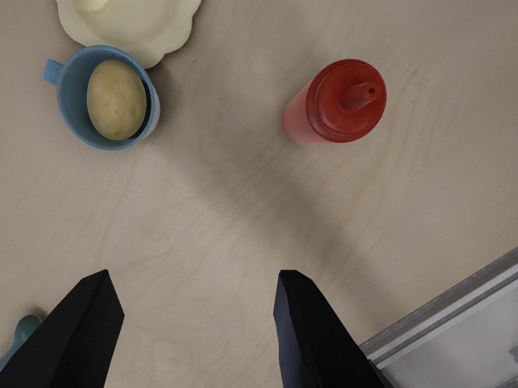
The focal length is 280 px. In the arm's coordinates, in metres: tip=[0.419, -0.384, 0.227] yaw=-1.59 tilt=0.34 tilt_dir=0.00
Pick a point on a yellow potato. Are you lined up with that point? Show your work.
Yellow potato: at (116, 92)
Spot straight below the gripper: (215, 204)
Offset right in the image ≈ -0.056 m
Offset up in the image ≈ 0.077 m
Image right, in the arm's axes = (cos(yaw), sin(yaw)) = (cos(-1.59), sin(-1.59)) = (-0.019, -1.000)
Image up, in the arm's axes = (-sin(yaw), cos(yaw)) = (1.000, -0.019)
Move = offset right × image right + offset up × image up = -0.056 × (-0.019, -1.000) + 0.077 × (1.000, -0.019) = (0.078, 0.055) m
Target = tip + move = (0.419, -0.384) + (0.078, 0.055) = (0.497, -0.329) m
Length of the move = √(0.078² + 0.055²) = 0.095 m
Lined up (within 0.02 m)? 0.095 ≥ 0.02, so no
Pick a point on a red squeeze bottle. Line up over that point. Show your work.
Red squeeze bottle: at (309, 121)
Spot straight below the gripper: (215, 204)
Offset right in the image ≈ 0.045 m
Offset up in the image ≈ 0.059 m
Image right, in the arm's axes = (cos(yaw), sin(yaw)) = (cos(-1.59), sin(-1.59)) = (-0.019, -1.000)
Image up, in the arm's axes = (-sin(yaw), cos(yaw)) = (1.000, -0.019)
Move = offset right × image right + offset up × image up = 0.045 × (-0.019, -1.000) + 0.059 × (1.000, -0.019) = (0.058, -0.046) m
Target = tip + move = (0.419, -0.384) + (0.058, -0.046) = (0.477, -0.430) m
Length of the move = √(0.058² + (-0.046)²) = 0.074 m
Lined up to begin with (within 0.02 m)? 0.074 ≥ 0.02, so no
